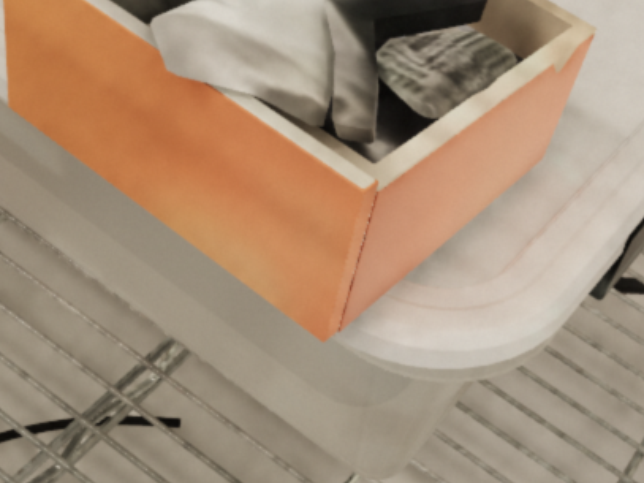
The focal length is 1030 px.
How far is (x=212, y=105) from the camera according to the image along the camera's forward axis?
0.28 meters

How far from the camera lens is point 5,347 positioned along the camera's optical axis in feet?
2.11

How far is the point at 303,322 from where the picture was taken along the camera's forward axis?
0.30 m

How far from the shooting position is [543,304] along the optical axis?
12.51 inches

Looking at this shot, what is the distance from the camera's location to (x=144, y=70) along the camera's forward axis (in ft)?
0.94

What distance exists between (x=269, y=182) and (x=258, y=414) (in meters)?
0.38

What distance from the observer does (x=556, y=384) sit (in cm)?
67.2

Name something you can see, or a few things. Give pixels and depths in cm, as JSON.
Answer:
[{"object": "dark bent bar", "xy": [355, 65], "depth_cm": 27.7}]

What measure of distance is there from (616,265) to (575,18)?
8.8cm

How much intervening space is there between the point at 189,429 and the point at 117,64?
366 millimetres

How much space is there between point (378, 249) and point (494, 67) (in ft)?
0.22

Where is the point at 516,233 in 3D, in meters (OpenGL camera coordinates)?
(0.067, 0.003, -0.350)

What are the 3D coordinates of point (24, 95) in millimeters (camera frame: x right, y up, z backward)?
(-92, 46, -333)

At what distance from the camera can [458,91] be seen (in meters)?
0.29

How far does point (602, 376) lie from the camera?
681mm
